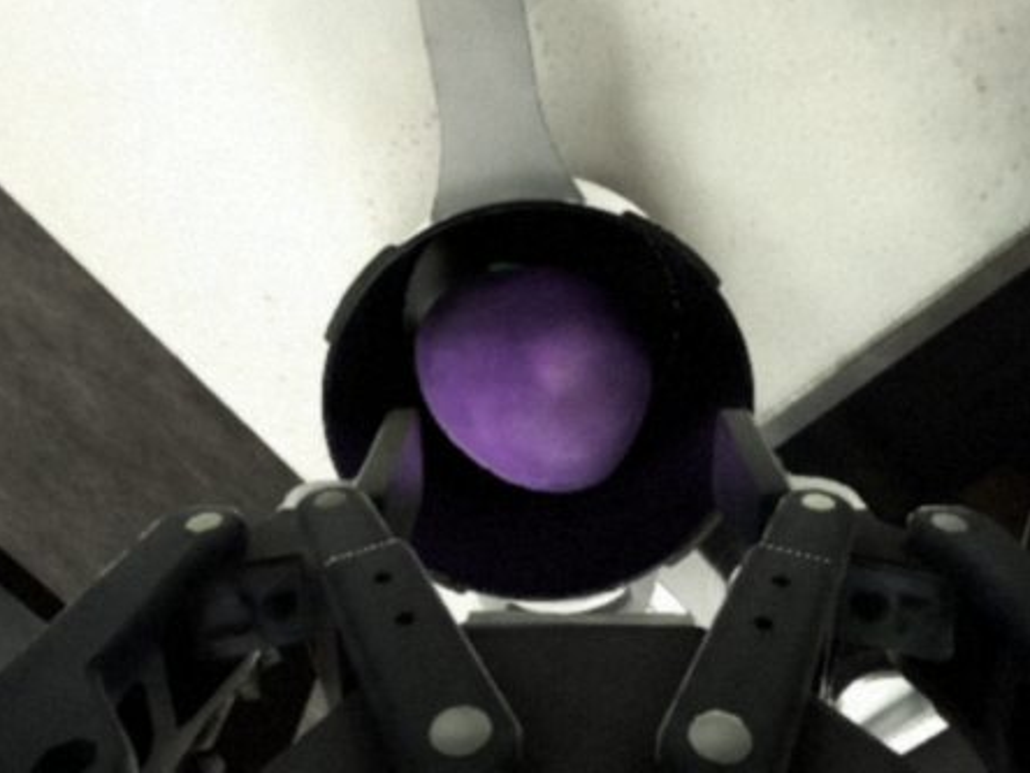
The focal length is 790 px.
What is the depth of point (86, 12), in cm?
25.3
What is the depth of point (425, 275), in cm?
27.6
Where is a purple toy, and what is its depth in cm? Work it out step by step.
Position in the image: (557, 374)
Opposite edges: (423, 318), (640, 426)
Span in pixels = √((640 - 423)² + (426 - 318)²) = 242 px
True span ≈ 7.5 cm
Depth = focal length · true span / span in pixels = 790 · 7.5 / 242 = 24.5 cm
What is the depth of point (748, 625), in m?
0.093
